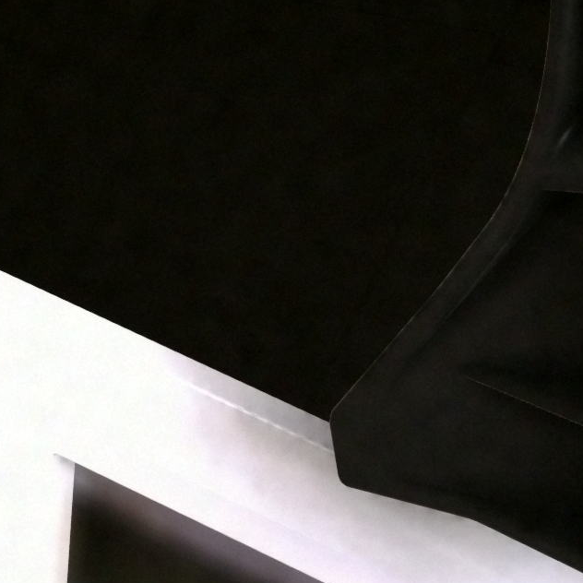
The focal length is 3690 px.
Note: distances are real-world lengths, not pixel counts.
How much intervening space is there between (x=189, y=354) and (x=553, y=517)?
6.219 ft

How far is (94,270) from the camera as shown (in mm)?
2512

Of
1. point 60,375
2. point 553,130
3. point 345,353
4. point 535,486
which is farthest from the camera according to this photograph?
point 345,353

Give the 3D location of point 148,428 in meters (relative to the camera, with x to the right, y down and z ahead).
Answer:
(-0.024, 0.023, 0.626)

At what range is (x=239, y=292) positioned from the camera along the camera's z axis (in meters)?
2.497

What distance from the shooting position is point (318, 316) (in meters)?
2.475

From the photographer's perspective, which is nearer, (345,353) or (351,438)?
(351,438)

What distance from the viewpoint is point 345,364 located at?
2.424 m

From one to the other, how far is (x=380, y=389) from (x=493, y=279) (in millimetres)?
31

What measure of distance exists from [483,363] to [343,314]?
194.7cm

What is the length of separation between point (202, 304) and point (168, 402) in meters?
1.859

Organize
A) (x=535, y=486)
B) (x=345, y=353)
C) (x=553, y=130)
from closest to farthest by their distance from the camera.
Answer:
1. (x=553, y=130)
2. (x=535, y=486)
3. (x=345, y=353)

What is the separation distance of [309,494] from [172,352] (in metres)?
0.036

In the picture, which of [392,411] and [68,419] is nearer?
[392,411]

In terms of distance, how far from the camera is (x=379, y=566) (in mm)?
607

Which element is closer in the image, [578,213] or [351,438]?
[578,213]

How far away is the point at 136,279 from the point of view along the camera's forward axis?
8.216ft

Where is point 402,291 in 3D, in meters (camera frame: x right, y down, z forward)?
(0.075, 0.000, 2.509)

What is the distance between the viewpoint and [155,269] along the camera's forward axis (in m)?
2.517

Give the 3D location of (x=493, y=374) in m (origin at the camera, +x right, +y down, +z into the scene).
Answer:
(0.029, 0.012, 0.530)

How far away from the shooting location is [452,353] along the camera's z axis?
0.537 metres

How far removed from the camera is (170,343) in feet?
7.989
